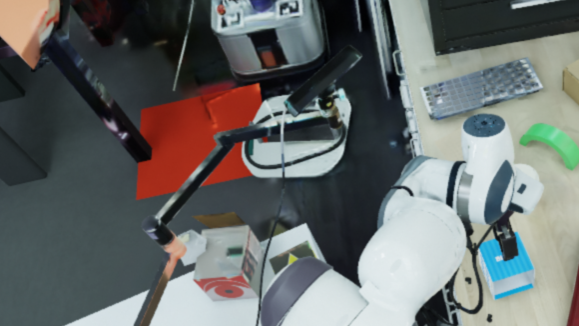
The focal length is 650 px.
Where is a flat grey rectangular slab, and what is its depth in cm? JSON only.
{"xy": [467, 99], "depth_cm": 170.9}
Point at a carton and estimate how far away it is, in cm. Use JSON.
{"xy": [224, 258], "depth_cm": 173.0}
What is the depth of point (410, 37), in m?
1.909
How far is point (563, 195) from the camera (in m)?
1.517
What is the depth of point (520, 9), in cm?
173.4
